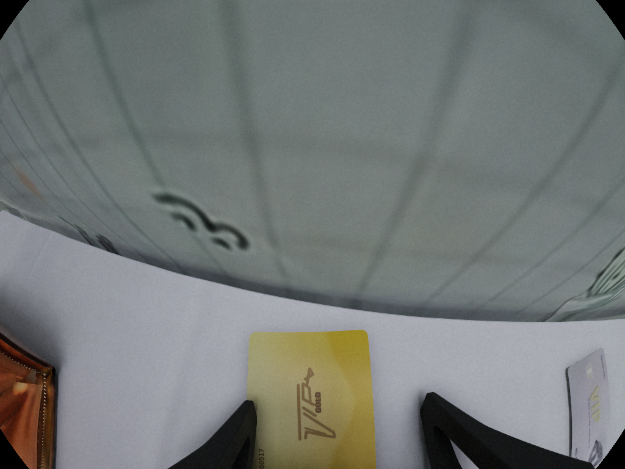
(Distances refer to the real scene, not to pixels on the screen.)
| dist point x=237, y=338 to point x=268, y=328 | 0.016 metres |
| camera range to point x=181, y=443 | 0.078 metres |
| depth to point x=368, y=418 | 0.086 metres |
| sensor-to-point x=530, y=361 distance | 0.091 metres |
| dist point x=406, y=388 to point x=426, y=329 | 0.031 metres |
| camera range to point x=406, y=388 | 0.094 metres |
| estimated depth of point x=237, y=338 | 0.110 metres |
